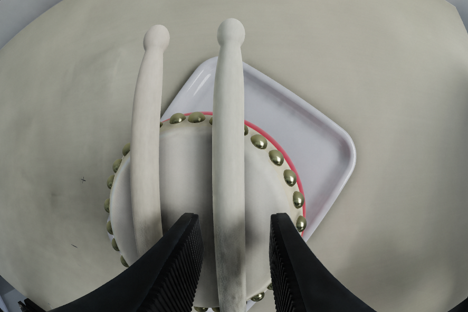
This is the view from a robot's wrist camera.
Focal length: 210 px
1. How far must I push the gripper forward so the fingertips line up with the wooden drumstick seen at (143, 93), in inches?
1.0 in
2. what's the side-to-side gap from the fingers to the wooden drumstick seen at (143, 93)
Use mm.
left 43 mm
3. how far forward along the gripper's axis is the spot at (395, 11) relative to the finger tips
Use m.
0.227 m
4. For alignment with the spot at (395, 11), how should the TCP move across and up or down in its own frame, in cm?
right 23.6 cm and up 19.4 cm
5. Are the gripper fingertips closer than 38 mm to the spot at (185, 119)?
no
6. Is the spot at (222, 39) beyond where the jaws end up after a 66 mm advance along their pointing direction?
no
